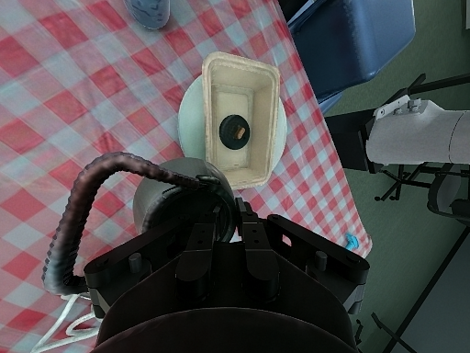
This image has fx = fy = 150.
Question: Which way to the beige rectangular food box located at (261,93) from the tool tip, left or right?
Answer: right

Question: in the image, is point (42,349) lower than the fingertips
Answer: yes

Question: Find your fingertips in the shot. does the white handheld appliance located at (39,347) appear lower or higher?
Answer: lower

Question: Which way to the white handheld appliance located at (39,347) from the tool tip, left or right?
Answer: left

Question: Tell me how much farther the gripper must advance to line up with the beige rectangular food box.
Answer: about 14cm

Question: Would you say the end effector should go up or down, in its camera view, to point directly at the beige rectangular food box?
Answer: up

